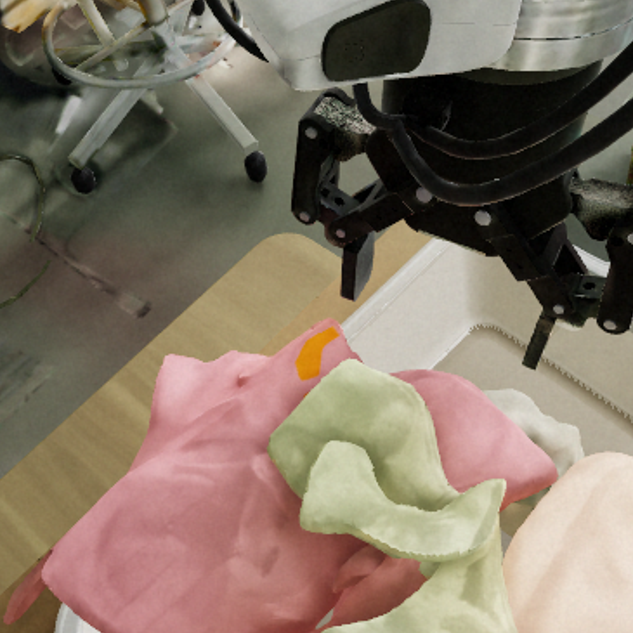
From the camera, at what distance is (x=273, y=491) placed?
17.67 inches

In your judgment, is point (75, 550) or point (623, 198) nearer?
point (623, 198)

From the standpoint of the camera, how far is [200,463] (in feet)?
1.446

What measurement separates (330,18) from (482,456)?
29.6 centimetres

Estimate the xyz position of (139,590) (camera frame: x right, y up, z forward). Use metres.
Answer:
(-0.085, -0.131, 0.416)

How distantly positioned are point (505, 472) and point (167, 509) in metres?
0.179

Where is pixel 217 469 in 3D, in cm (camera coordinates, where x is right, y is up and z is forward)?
(-5.0, -7.7, 44.0)

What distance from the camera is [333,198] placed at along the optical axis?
0.389 metres

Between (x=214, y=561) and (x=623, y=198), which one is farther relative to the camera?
(x=214, y=561)

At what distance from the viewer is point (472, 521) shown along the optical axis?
413mm

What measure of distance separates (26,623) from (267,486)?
0.643 feet

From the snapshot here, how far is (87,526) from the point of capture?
1.411 ft

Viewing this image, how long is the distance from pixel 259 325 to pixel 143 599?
1.809ft

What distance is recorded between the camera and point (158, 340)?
956mm

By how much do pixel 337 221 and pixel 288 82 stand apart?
14.3 centimetres

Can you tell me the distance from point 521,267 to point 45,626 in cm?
36.4

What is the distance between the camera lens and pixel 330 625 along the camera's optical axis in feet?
1.413

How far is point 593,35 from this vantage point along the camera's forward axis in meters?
0.249

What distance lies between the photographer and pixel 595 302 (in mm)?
353

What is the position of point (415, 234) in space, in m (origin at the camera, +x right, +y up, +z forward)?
(0.074, 0.062, 0.664)
